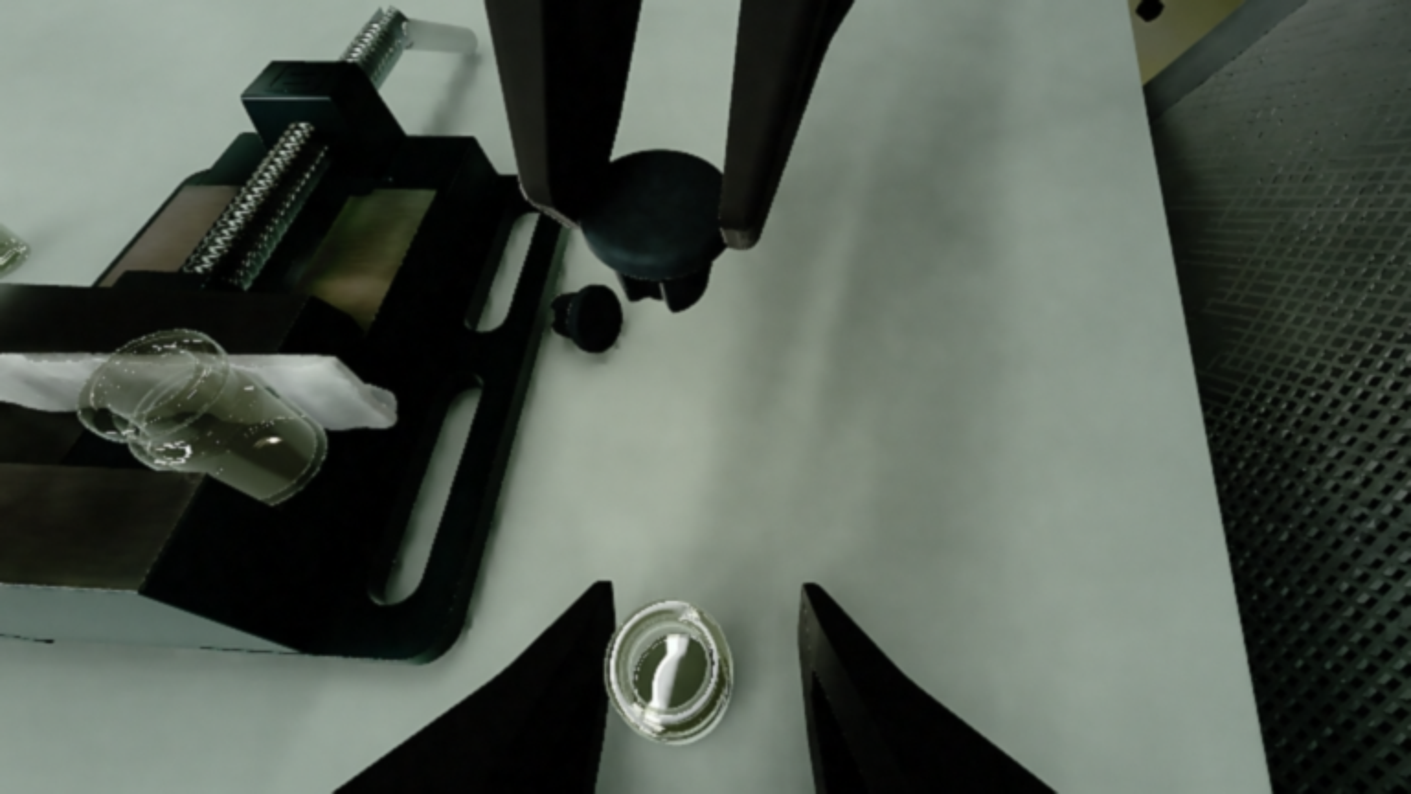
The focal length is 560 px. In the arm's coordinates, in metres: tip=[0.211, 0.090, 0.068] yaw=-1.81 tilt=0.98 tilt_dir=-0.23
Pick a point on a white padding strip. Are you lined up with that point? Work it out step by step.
White padding strip: pixel (340, 397)
Going straight down, the gripper lands at: (708, 625)
Gap right in the image ≈ -0.070 m
Gap up in the image ≈ 0.033 m
Image right, in the arm's axes = (cos(yaw), sin(yaw)) = (cos(-1.81), sin(-1.81)) = (-0.237, -0.972)
Image up, in the arm's axes = (-sin(yaw), cos(yaw)) = (0.972, -0.237)
Move = gap right × image right + gap up × image up = -0.070 × (-0.237, -0.972) + 0.033 × (0.972, -0.237) = (0.049, 0.060) m
Target = tip + move = (0.211, 0.090) + (0.049, 0.060) = (0.260, 0.150) m
Length of the move = √(0.049² + 0.060²) = 0.077 m
Lined up (within 0.02 m)? 0.077 ≥ 0.02, so no
